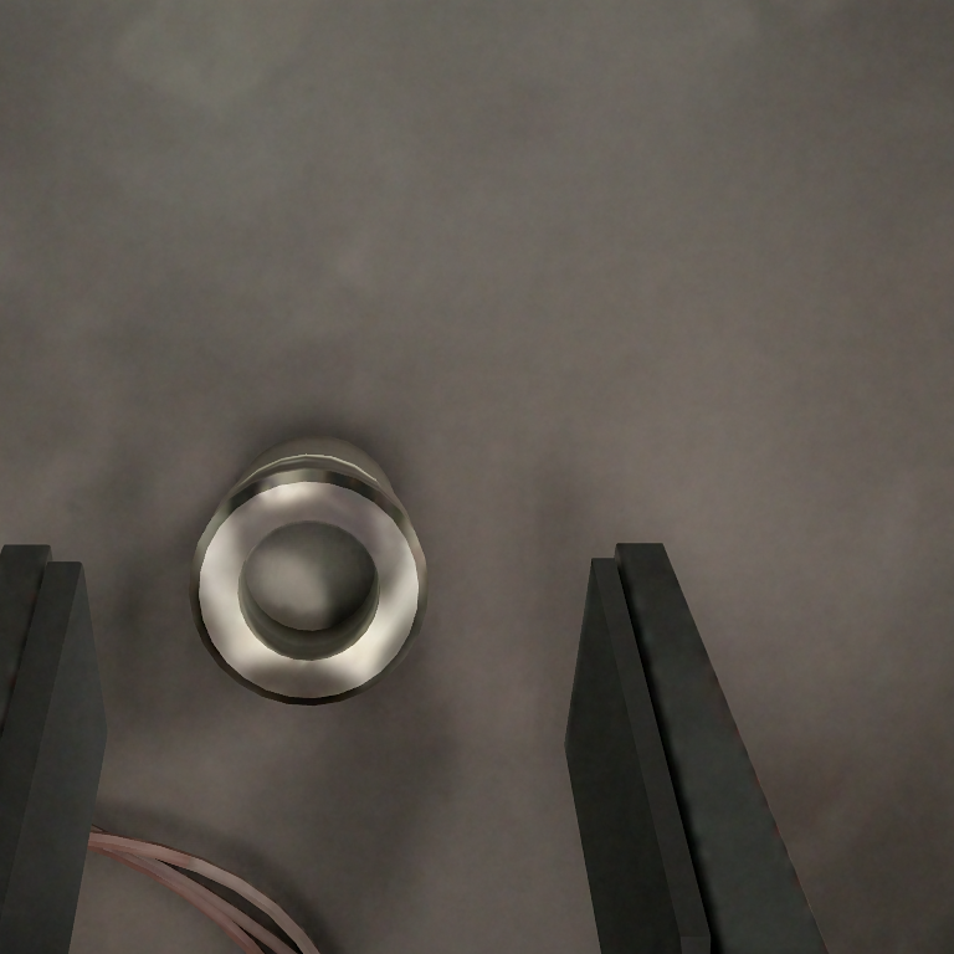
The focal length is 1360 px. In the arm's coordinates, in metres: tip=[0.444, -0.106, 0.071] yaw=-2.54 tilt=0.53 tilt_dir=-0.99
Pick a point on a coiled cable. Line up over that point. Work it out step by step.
Coiled cable: at (234, 917)
Spot straight below the gripper: (329, 570)
Gap right in the picture ≈ -0.012 m
Gap up in the picture ≈ -0.044 m
Picture right, in the arm's axes = (cos(yaw), sin(yaw)) = (cos(-2.54), sin(-2.54)) = (-0.824, -0.566)
Picture up, in the arm's axes = (-sin(yaw), cos(yaw)) = (0.566, -0.824)
Move = gap right × picture right + gap up × picture up = -0.012 × (-0.824, -0.566) + (-0.044) × (0.566, -0.824) = (-0.015, 0.043) m
New position = tip + move = (0.444, -0.106) + (-0.015, 0.043) = (0.429, -0.063) m
Length of the move = √((-0.015)² + 0.043²) = 0.046 m
Lined up to begin with (within 0.02 m)? 0.046 ≥ 0.02, so no
